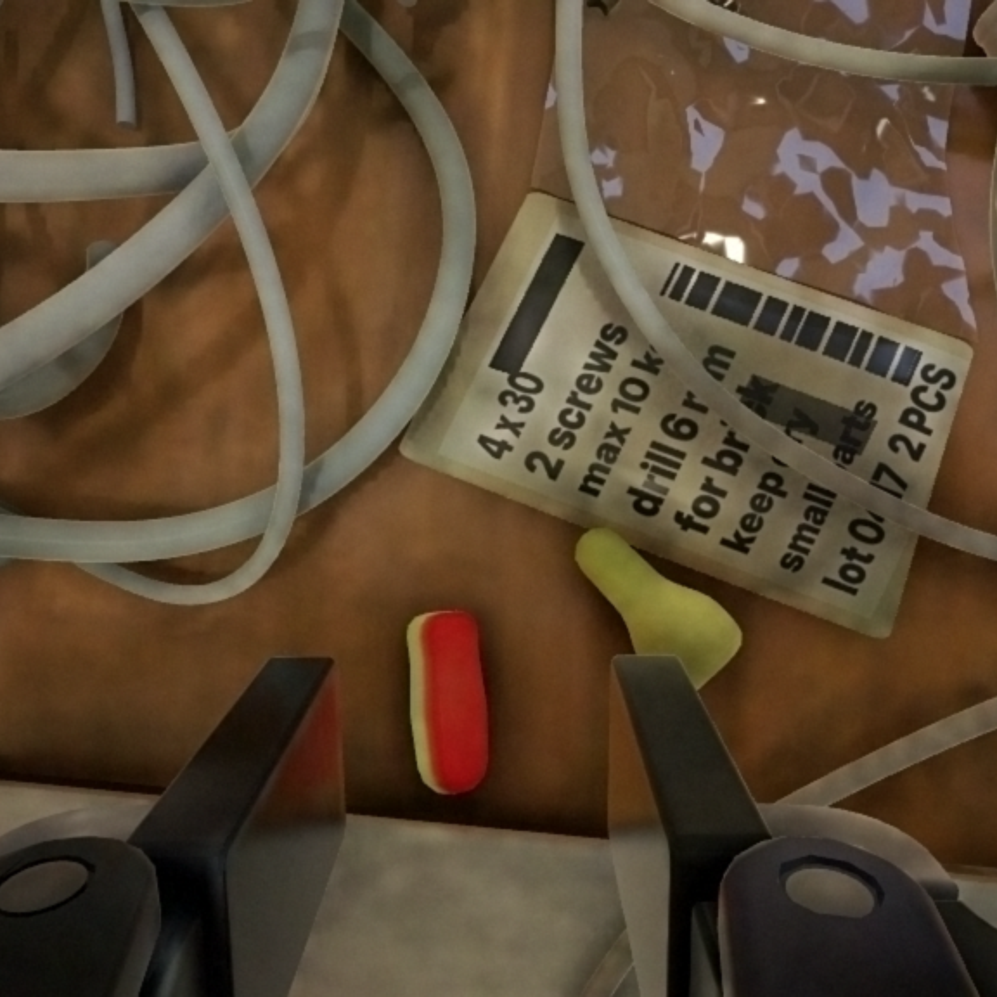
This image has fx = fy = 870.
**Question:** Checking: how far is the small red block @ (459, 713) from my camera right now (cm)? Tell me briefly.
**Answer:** I'd estimate 12.5 centimetres.

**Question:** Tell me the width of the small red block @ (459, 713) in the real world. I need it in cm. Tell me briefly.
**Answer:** Close to 1.1 centimetres.

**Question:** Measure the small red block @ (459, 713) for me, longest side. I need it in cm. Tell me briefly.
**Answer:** Somewhere around 2.6 centimetres.

